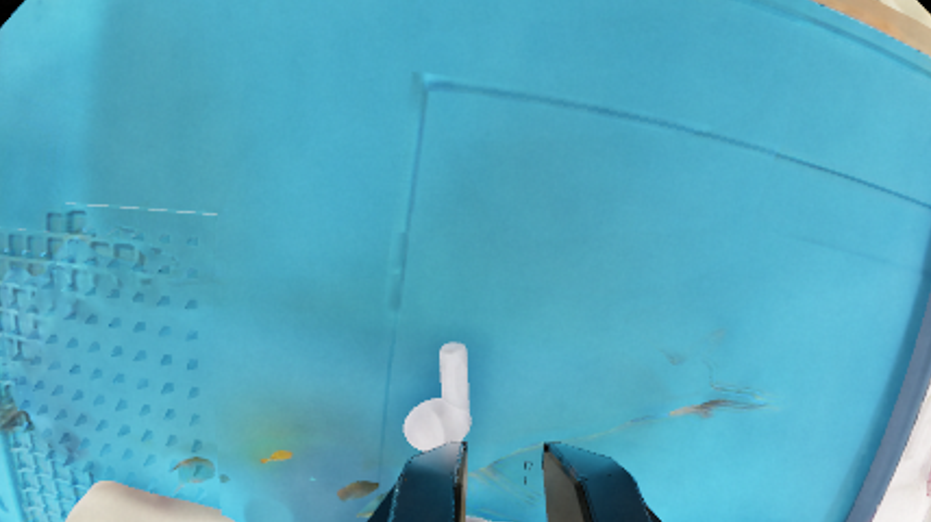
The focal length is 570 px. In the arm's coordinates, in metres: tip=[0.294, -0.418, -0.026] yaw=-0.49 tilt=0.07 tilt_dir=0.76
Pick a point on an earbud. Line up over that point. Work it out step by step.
Earbud: pixel (431, 427)
Where the gripper would land: (495, 385)
Error right in the picture: about -0.014 m
Error up in the picture: about -0.008 m
Picture right, in the arm's axes = (cos(yaw), sin(yaw)) = (cos(-0.49), sin(-0.49)) = (0.882, -0.471)
Picture up, in the arm's axes = (-sin(yaw), cos(yaw)) = (0.471, 0.882)
Move = error right * picture right + error up * picture up = -0.014 * (0.882, -0.471) + (-0.008) * (0.471, 0.882) = (-0.016, 0.000) m
Goal = tip + move = (0.294, -0.418) + (-0.016, 0.000) = (0.278, -0.418) m
Distance to move = sqrt((-0.016)^2 + 0.000^2) = 0.016 m
Lined up before the move (within 0.02 m)? 0.016 < 0.02, so yes
